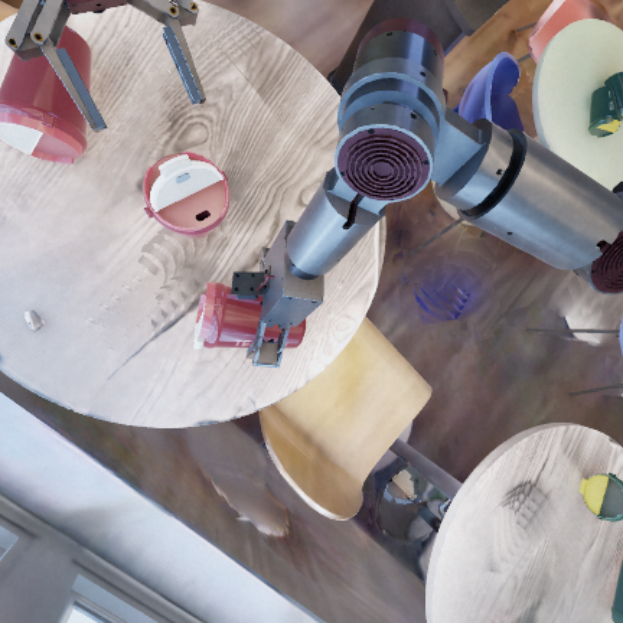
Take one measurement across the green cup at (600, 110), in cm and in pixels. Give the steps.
Actual size ~ 15.5 cm
Edge pixels: (595, 89), (607, 136)
Size in pixels = sqrt((607 - 595)**2 + (136 - 89)**2) = 49 px
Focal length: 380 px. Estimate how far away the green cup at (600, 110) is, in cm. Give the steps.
Depth = focal length * actual size / size in pixels = 380 * 15.5 / 49 = 120.2 cm
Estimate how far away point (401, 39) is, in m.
0.246
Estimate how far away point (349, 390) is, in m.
0.949
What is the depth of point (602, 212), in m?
0.287
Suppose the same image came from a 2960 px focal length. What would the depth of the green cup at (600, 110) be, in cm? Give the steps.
Depth = focal length * actual size / size in pixels = 2960 * 15.5 / 49 = 936.3 cm
